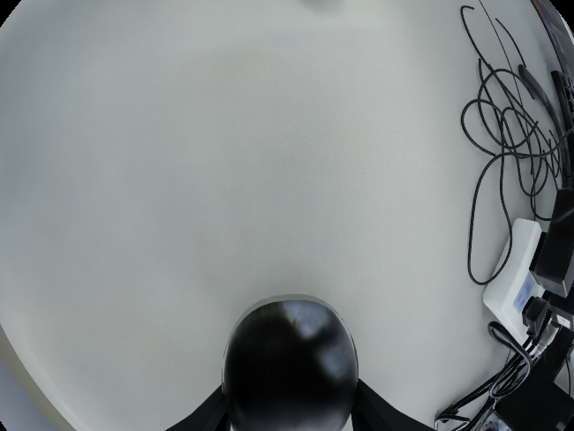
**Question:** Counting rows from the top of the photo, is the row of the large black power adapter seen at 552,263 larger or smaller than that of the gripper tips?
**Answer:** Smaller

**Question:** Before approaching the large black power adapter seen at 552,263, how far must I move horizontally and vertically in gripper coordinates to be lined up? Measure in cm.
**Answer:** 21.6 centimeters right; 4.4 centimeters up

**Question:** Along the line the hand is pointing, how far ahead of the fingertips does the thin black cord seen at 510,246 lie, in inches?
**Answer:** 2.0 inches

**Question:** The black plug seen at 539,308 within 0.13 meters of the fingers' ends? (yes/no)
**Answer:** No

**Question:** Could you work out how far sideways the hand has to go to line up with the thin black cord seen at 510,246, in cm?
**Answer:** 18.4 centimeters right

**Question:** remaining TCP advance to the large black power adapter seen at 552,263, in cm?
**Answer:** 1.9 centimeters

